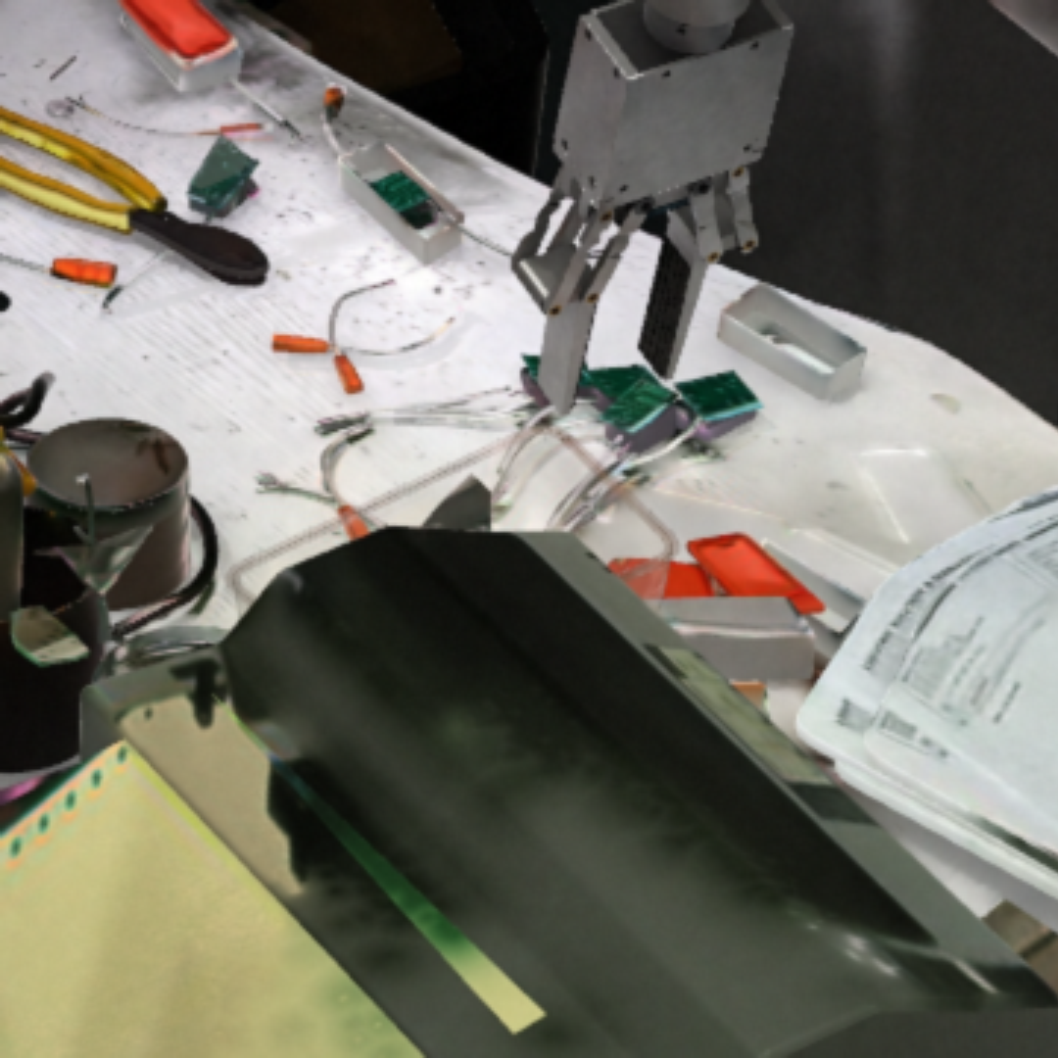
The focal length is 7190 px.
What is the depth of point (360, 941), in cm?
272.4
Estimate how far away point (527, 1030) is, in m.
2.689
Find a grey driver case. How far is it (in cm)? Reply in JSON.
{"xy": [386, 218], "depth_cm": 330.5}
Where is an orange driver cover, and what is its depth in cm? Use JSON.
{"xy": [724, 565], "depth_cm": 308.0}
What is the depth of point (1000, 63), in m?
3.410
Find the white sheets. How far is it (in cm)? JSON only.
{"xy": [865, 683], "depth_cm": 300.9}
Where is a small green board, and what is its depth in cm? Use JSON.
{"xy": [204, 192], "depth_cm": 330.7}
